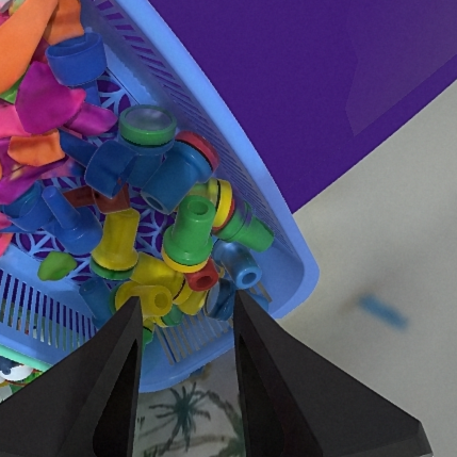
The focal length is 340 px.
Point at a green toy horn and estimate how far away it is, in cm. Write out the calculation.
Location: (193, 250)
Opposite edges: (178, 271), (203, 197)
Span in pixels = √((203 - 178)² + (271 - 197)²) = 78 px
True span ≈ 3.5 cm
Distance from the camera = focal length · true span / span in pixels = 340 · 3.5 / 78 = 15.3 cm
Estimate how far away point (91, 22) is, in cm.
10.3
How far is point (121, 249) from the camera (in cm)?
14.9
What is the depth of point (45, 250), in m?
0.16
